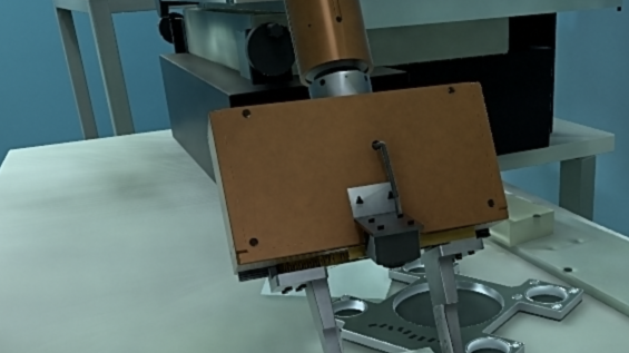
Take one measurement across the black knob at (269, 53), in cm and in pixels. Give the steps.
Actual size ≈ 5.1 cm
Edge pixels: (263, 22), (274, 75)
Size in pixels = √((274 − 263)² + (75 − 22)²) = 54 px
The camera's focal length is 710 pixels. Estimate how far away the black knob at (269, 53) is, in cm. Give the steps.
Distance from the camera = focal length × actual size ÷ size in pixels = 710 × 5.1 ÷ 54 = 67.1 cm
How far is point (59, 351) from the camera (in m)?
0.506
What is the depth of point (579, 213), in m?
1.053
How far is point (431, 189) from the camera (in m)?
0.397
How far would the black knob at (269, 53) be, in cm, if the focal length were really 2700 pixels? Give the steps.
Distance from the camera = focal length × actual size ÷ size in pixels = 2700 × 5.1 ÷ 54 = 255.0 cm
